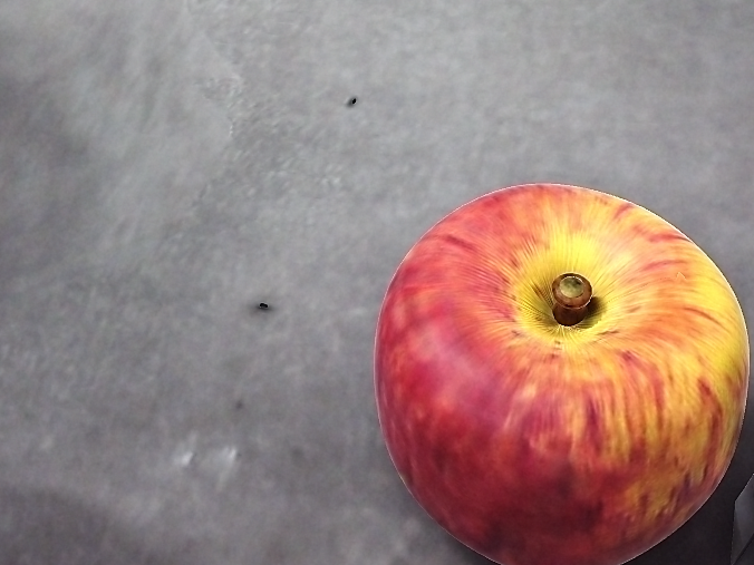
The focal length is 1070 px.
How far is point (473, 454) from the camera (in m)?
0.181
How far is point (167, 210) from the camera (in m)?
0.290
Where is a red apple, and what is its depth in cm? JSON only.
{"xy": [530, 383], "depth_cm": 17.8}
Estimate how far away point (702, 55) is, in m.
0.299
